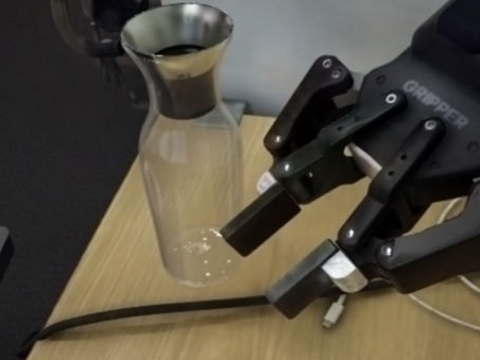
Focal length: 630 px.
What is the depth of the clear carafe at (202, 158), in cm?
52.6
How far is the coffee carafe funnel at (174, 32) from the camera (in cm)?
45.8
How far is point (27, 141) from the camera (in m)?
2.008
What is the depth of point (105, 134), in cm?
201.6
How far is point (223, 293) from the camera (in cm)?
60.2
